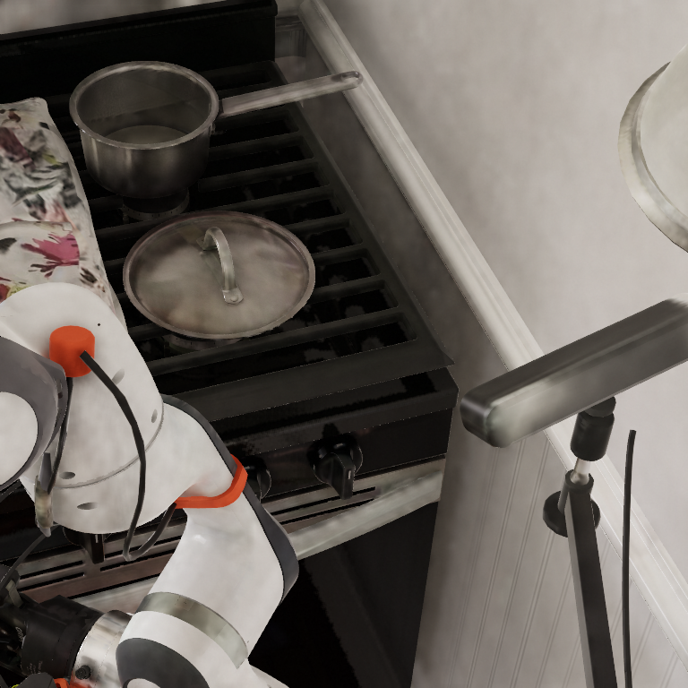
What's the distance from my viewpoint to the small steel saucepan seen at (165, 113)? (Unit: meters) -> 1.69
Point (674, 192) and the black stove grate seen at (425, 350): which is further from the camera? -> black stove grate seen at (425, 350)
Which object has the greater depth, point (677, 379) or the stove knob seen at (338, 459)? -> stove knob seen at (338, 459)
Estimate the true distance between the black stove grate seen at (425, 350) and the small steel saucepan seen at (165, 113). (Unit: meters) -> 0.44
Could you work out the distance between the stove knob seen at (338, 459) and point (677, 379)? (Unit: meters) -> 0.38
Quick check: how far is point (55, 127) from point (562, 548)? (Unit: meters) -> 0.70
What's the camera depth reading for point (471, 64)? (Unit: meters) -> 1.52
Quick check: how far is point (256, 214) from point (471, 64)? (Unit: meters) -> 0.32
